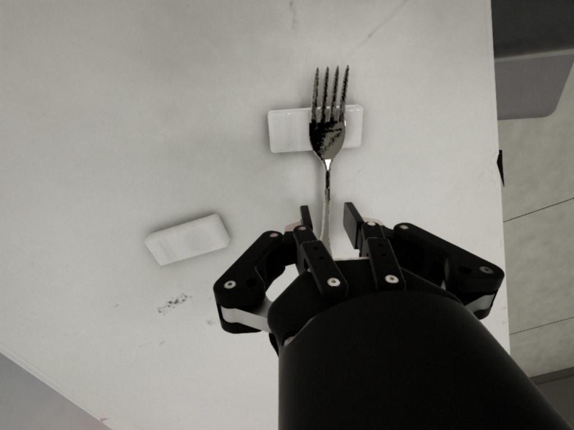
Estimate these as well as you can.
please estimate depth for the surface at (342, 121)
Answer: 18.7 cm
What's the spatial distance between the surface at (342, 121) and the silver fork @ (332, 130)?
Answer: 0.9 cm
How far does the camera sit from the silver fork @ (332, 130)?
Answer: 19.0 cm
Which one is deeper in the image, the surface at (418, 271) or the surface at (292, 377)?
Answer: The surface at (418, 271)
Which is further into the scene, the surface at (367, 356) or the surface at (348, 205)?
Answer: The surface at (348, 205)
